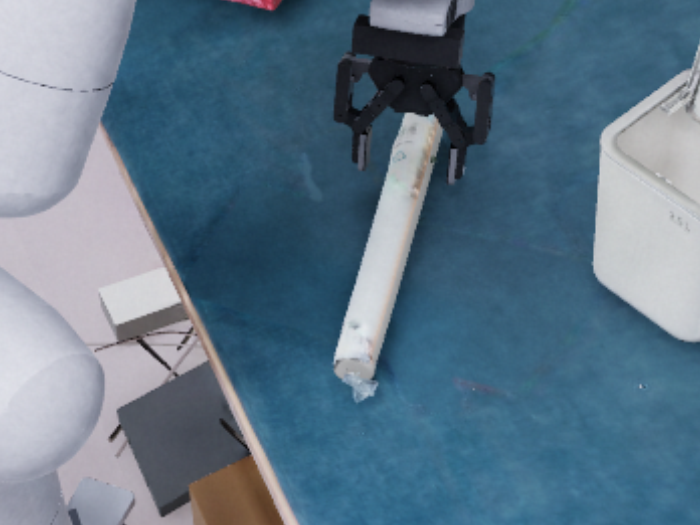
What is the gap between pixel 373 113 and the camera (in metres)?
1.678

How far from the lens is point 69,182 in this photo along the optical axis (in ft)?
3.729

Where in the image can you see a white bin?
[660,204]

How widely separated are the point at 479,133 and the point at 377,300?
0.184m

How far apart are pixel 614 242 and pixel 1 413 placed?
0.656 m

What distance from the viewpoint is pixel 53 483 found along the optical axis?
1.316m

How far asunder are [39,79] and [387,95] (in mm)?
624

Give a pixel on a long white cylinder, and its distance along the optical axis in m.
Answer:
[377,276], 1.617 m

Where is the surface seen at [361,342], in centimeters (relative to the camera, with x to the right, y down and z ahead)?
(0.9, 6.6, 157.2)

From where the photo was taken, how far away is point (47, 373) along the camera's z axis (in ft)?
3.671

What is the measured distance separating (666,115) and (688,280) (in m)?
0.155

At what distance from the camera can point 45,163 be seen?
1.110m

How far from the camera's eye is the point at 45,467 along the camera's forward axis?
1.145 meters

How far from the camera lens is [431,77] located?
5.435 ft

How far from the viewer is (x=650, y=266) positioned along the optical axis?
157.7cm

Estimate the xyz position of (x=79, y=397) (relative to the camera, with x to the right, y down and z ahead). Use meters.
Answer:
(-0.161, 0.080, 1.134)
